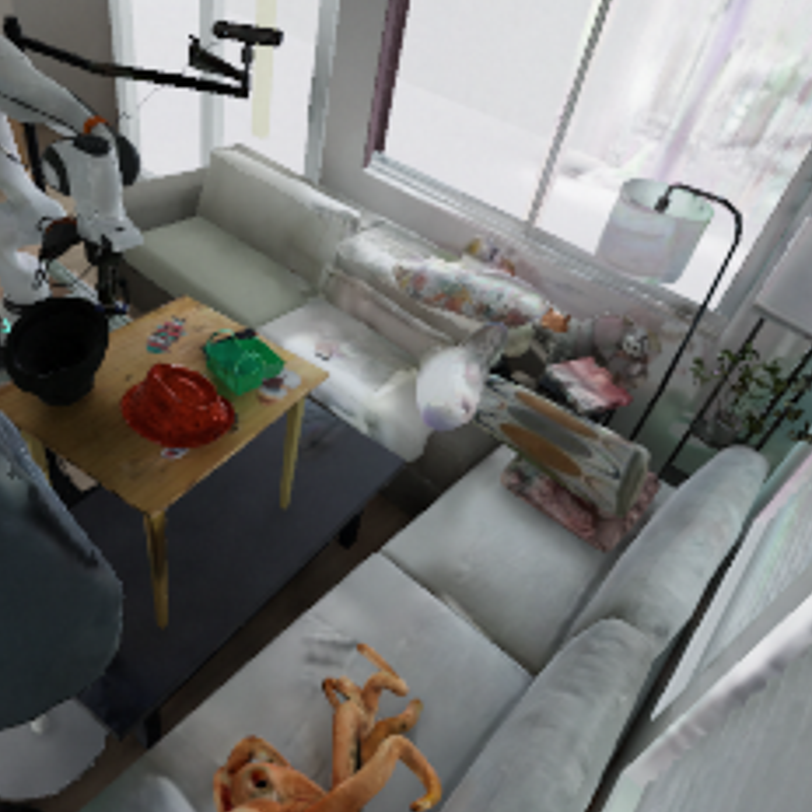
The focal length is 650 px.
Edge to edge, how wide is the black hat at column 57, row 334 (cm)? Answer in JSON. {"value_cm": 20}
depth from camera for the patterned cushion at column 537, row 439
Report lengths in cm. Answer in JSON. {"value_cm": 205}
Give me the depth of the black hat at column 57, row 334. Report lengths in cm. Answer in JSON. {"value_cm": 149}
